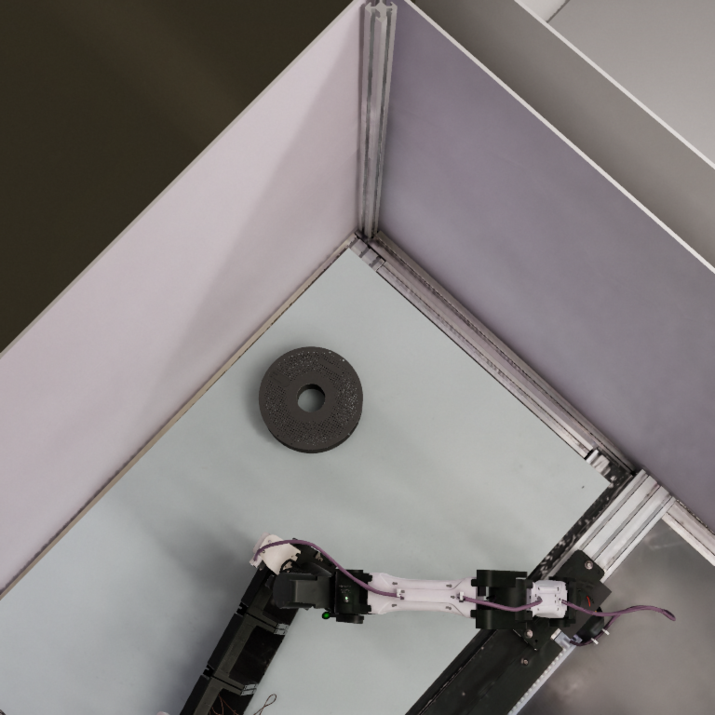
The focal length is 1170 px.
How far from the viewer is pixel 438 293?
2.40 metres

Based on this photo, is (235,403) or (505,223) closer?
(505,223)

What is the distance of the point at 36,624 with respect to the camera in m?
2.23

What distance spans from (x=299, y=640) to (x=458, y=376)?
1.963ft

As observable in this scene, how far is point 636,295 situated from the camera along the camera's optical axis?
1.64m

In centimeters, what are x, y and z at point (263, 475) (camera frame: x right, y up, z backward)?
(-18.5, -23.0, -228.6)

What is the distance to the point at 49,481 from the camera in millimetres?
1954

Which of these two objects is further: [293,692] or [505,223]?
[293,692]

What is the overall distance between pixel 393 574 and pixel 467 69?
110.5 cm

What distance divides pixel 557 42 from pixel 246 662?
1.30 metres

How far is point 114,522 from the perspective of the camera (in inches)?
89.25

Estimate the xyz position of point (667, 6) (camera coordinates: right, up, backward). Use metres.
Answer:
(0.659, 0.744, -2.479)

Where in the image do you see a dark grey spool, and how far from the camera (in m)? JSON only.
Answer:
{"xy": [326, 418], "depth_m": 2.306}

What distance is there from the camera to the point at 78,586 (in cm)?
224.4

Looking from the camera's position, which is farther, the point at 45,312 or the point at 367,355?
the point at 367,355

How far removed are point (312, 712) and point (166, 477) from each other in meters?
0.53

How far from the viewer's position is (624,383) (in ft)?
6.53

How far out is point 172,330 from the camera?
1.88 meters
